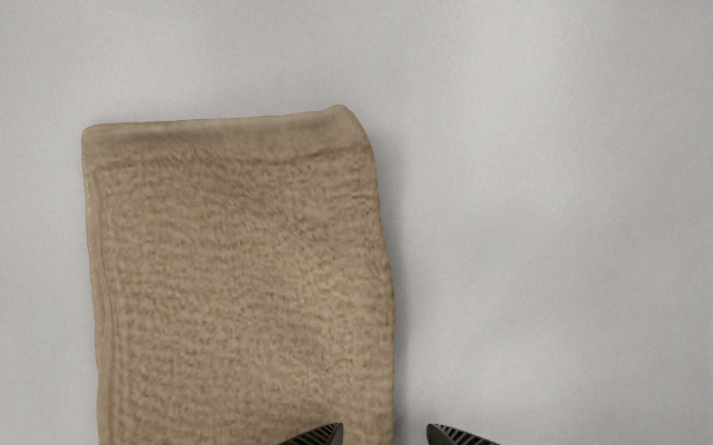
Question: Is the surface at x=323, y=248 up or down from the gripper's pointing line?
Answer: Up

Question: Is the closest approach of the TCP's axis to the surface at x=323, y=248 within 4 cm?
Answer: No

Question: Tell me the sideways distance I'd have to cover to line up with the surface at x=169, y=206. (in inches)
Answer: Left by 4.3 in

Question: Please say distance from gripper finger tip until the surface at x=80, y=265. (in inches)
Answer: 7.4 in

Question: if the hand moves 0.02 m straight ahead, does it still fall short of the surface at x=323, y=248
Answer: No

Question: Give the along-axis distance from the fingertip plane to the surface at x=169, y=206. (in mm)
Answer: 19 mm

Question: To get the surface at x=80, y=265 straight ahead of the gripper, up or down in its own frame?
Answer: Up

